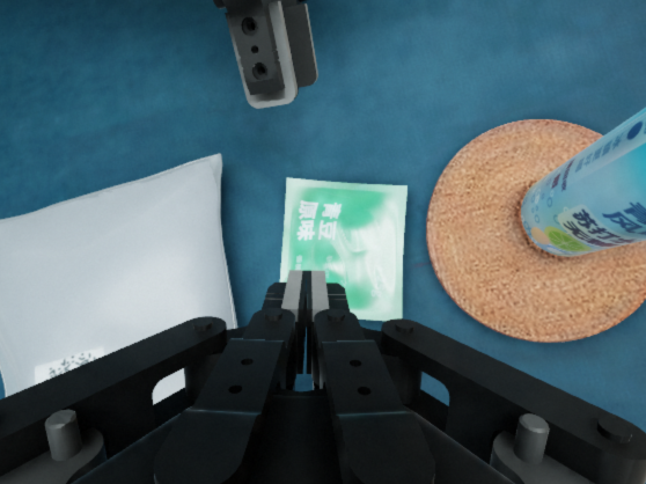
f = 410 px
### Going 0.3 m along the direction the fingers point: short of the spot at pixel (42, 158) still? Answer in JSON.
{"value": false}

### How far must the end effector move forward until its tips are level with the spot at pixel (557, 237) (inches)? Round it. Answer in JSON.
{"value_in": 4}

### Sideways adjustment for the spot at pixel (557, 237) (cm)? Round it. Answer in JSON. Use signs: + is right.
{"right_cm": 15}

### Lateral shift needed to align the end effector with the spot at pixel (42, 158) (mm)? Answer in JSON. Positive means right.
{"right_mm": -215}

